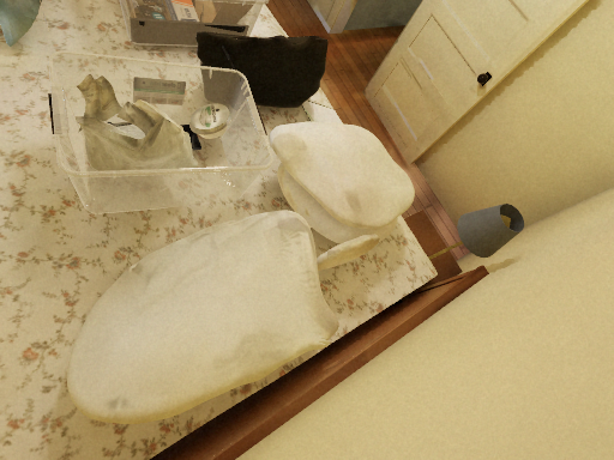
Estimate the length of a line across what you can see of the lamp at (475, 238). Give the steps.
True size ~ 17.1 cm
Edges: (469, 212), (480, 257)
Size in pixels = sqrt((480 - 469)**2 + (257 - 212)**2) = 46 px
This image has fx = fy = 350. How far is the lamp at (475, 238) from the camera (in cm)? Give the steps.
Depth = focal length * true size / size in pixels = 350 * 17.1 / 46 = 130.1 cm
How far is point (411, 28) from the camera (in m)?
2.285
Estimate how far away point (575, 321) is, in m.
0.518
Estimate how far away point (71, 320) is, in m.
0.911
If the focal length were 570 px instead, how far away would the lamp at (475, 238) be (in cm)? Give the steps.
Depth = focal length * true size / size in pixels = 570 * 17.1 / 46 = 211.9 cm
